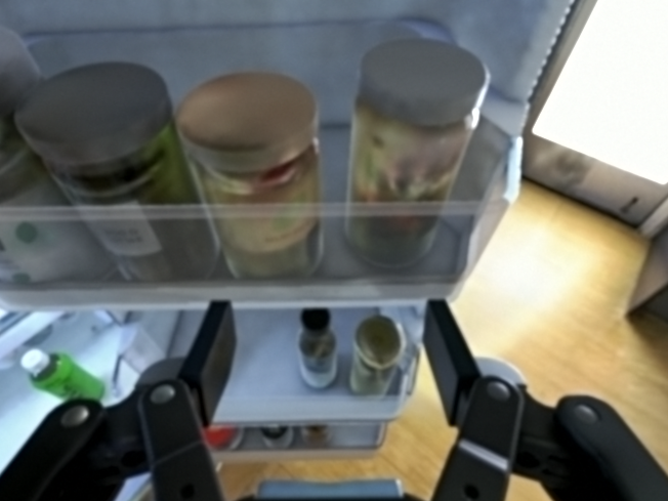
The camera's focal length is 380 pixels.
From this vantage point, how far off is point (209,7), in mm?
272 millimeters
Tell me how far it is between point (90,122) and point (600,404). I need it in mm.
198 millimeters
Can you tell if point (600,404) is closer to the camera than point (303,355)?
yep
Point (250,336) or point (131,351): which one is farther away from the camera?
point (250,336)
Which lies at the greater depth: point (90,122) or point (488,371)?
point (90,122)
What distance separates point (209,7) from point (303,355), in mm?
335 millimeters
